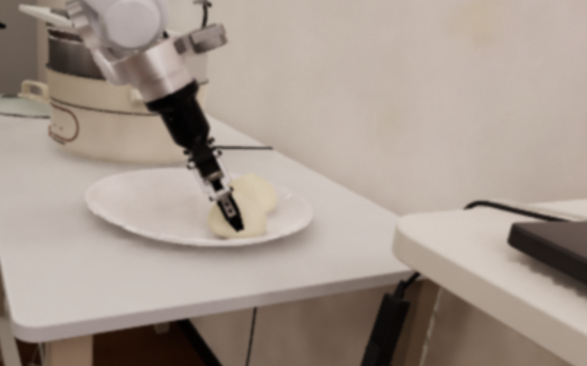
**Tell me how far into the scene the point at 44,249 sits, measured from the camera.**
around 64.2 cm

**What's the as-the-crow-flies distance from the cream electric pot at 87,143 to the clear glass lid at 21,103?**
around 47.0 cm

**What's the 3D distance the point at 177,42 to the point at 518,287?**
around 46.1 cm

**What's the z-distance of the clear glass lid at 21,103 from the camera?**
around 135.5 cm

**What's the camera's distance to the point at 579,292?**
around 35.4 cm

**Give the depth of the cream electric pot at 87,143 relative to the camera.**
around 100.2 cm

**What distance is the point at 119,143 from the camera at?**
around 100.0 cm

**Which is further off, the point at 81,295 or the point at 177,42?**
the point at 177,42

